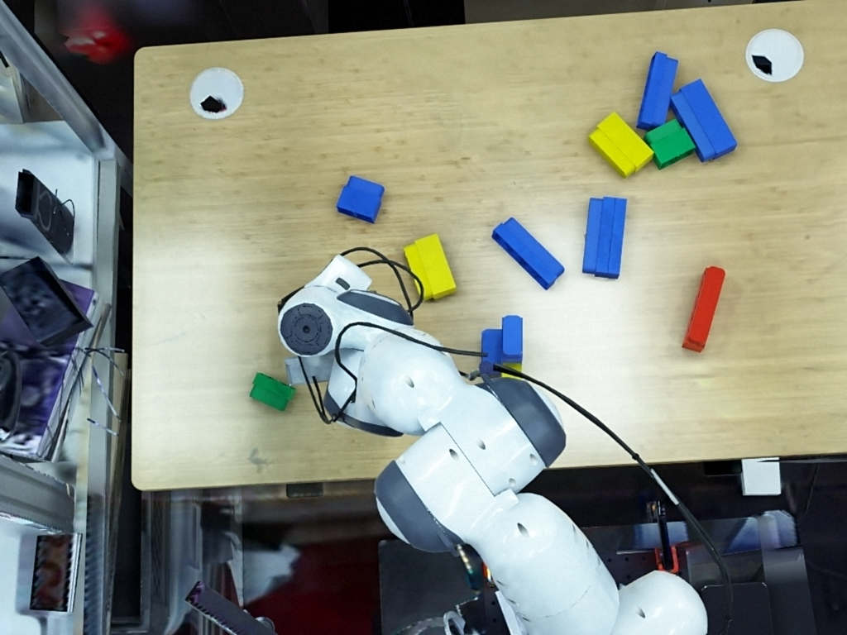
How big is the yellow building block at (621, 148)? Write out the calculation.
True span ≈ 9.8 cm
Opposite edges: (598, 124), (640, 168)
Span in pixels = √((640 − 598)² + (168 − 124)²) = 61 px
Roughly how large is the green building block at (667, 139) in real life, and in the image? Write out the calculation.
True span ≈ 6.5 cm
Opposite edges: (660, 125), (678, 161)
Span in pixels = √((678 − 660)² + (161 − 125)²) = 40 px
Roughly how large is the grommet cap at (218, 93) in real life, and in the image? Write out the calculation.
True span ≈ 8.9 cm
Opposite edges: (189, 93), (241, 93)
Span in pixels = 241 − 189 = 52 px
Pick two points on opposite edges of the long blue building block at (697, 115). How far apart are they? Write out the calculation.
True span ≈ 13.1 cm
Opposite edges: (681, 86), (721, 156)
Span in pixels = √((721 − 681)² + (156 − 86)²) = 81 px
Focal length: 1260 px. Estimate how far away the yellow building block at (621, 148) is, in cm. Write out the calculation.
Depth = focal length × true span ÷ span in pixels = 1260 × 9.8 ÷ 61 = 202.4 cm
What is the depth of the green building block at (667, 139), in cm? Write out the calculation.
Depth = focal length × true span ÷ span in pixels = 1260 × 6.5 ÷ 40 = 204.8 cm
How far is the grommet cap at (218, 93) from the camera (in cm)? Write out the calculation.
Depth = focal length × true span ÷ span in pixels = 1260 × 8.9 ÷ 52 = 215.7 cm
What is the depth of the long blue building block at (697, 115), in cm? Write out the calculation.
Depth = focal length × true span ÷ span in pixels = 1260 × 13.1 ÷ 81 = 203.8 cm
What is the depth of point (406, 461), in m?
1.324
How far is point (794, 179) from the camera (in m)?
2.034
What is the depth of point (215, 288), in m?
2.052
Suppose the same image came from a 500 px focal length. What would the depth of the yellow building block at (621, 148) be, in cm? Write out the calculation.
Depth = focal length × true span ÷ span in pixels = 500 × 9.8 ÷ 61 = 80.3 cm
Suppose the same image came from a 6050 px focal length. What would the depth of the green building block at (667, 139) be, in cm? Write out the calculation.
Depth = focal length × true span ÷ span in pixels = 6050 × 6.5 ÷ 40 = 983.1 cm
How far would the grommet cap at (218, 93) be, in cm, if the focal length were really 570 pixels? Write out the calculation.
Depth = focal length × true span ÷ span in pixels = 570 × 8.9 ÷ 52 = 97.6 cm
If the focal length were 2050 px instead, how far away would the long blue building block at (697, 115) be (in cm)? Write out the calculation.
Depth = focal length × true span ÷ span in pixels = 2050 × 13.1 ÷ 81 = 331.5 cm
